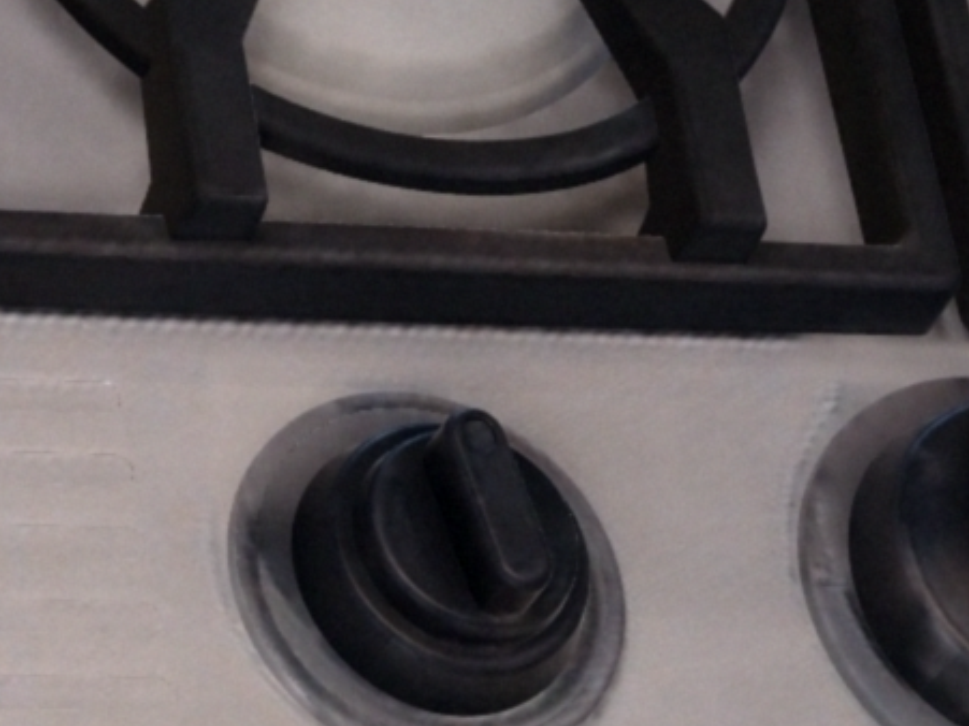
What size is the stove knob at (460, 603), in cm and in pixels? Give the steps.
Physical size ≈ 3.5 cm
Endpoints: (376, 434), (513, 708)
Size in pixels = sqrt((513 - 376)^2 + (708 - 434)^2) = 306 px
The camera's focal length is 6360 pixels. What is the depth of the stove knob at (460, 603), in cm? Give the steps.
Depth = focal length * physical size / size in pixels = 6360 * 3.5 / 306 = 72.7 cm
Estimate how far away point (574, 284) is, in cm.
75.7
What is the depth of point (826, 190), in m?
0.791
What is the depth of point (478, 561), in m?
0.719
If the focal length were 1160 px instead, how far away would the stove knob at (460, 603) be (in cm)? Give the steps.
Depth = focal length * physical size / size in pixels = 1160 * 3.5 / 306 = 13.3 cm
